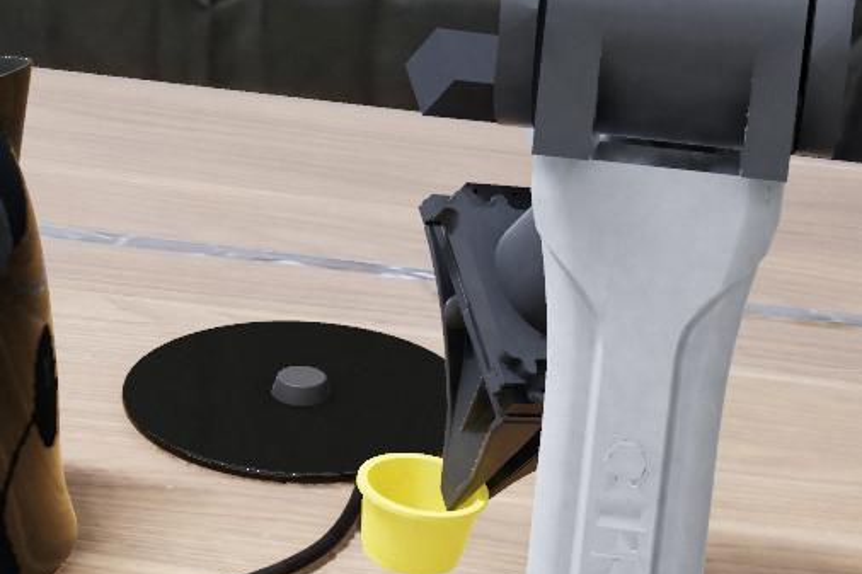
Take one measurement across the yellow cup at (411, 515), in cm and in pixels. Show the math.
Actual size ≈ 4.7 cm
Endpoints: (363, 515), (476, 515)
Apparent size = 476 − 363 = 113 px
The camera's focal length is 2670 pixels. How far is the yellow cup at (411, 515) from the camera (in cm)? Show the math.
Distance = focal length × actual size ÷ apparent size = 2670 × 4.7 ÷ 113 = 111.1 cm
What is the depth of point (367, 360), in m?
1.368
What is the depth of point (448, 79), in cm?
105.2
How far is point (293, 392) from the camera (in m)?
1.313
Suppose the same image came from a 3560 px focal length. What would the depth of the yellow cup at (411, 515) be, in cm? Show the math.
Distance = focal length × actual size ÷ apparent size = 3560 × 4.7 ÷ 113 = 148.1 cm
